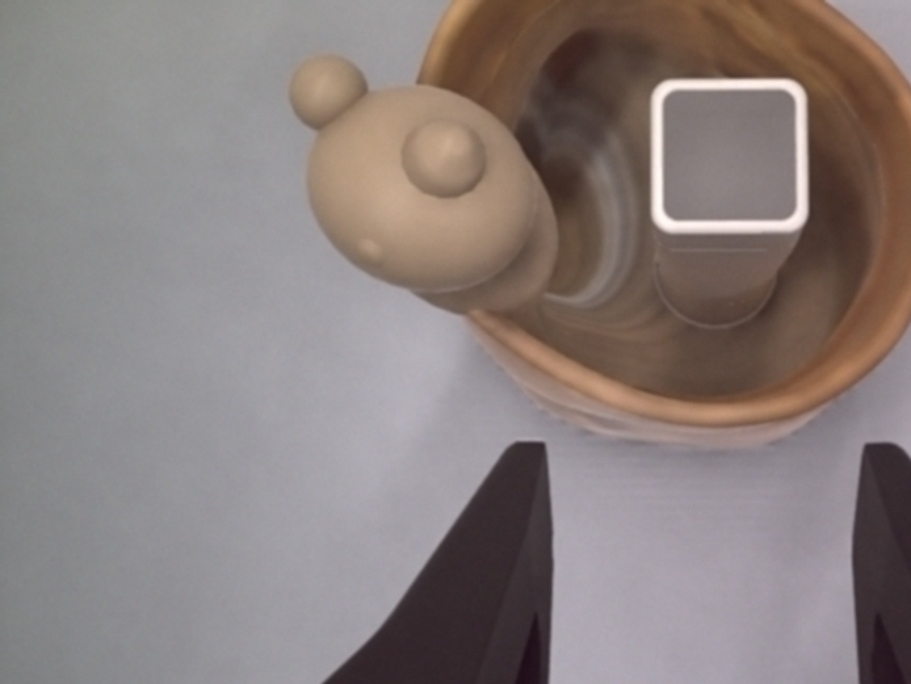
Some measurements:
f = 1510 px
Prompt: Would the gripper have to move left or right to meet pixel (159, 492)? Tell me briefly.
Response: Left, I think.

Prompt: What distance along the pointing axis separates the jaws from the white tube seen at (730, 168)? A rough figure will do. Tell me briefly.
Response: Something like 8 centimetres.

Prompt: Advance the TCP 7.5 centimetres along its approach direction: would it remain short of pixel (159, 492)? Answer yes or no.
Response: yes

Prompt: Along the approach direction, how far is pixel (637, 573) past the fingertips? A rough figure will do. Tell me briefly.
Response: About 9 centimetres along the axis.

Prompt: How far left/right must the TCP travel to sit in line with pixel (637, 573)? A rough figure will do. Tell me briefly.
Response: Roughly 1 centimetre left.

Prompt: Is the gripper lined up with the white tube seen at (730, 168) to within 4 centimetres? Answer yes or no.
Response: yes

